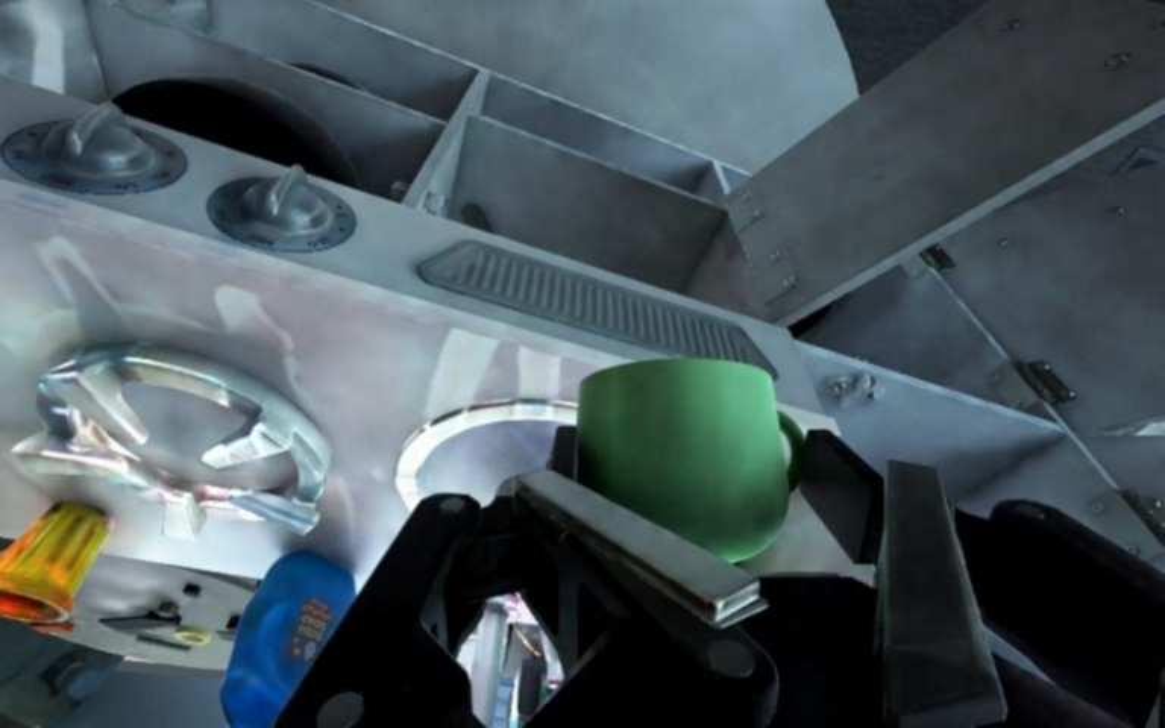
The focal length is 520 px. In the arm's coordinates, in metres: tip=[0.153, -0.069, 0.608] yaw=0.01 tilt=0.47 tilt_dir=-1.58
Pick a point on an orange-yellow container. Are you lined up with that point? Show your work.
Orange-yellow container: pixel (47, 577)
Where the gripper would land: (626, 48)
Error right in the image ≈ -0.335 m
Error up in the image ≈ -0.156 m
Image right, in the arm's axes = (cos(yaw), sin(yaw)) = (cos(0.01), sin(0.01)) = (1.000, 0.010)
Image up, in the arm's axes = (-sin(yaw), cos(yaw)) = (-0.010, 1.000)
Move = error right × image right + error up × image up = -0.335 × (1.000, 0.010) + (-0.156) × (-0.010, 1.000) = (-0.333, -0.159) m
Goal = tip + move = (0.153, -0.069) + (-0.333, -0.159) = (-0.180, -0.228) m
Distance to move = √((-0.333)² + (-0.159)²) = 0.369 m
Lined up (within 0.02 m)? 0.369 ≥ 0.02, so no
